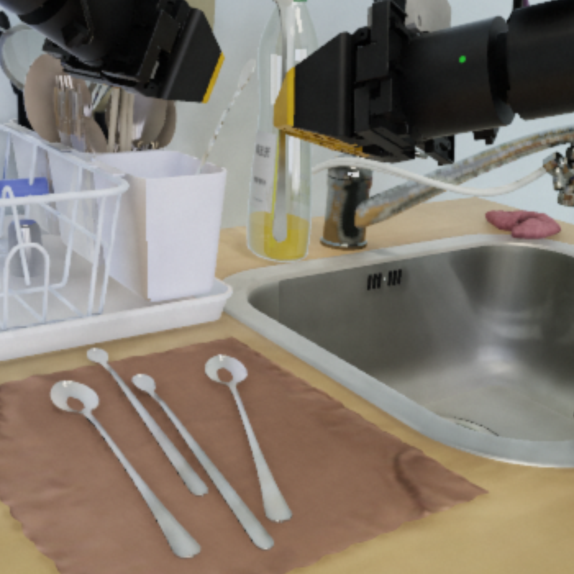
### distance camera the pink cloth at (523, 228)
93.6 cm

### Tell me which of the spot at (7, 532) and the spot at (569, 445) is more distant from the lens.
the spot at (569, 445)

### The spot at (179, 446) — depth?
45.8 cm

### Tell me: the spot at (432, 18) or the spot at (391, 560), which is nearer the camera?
the spot at (391, 560)

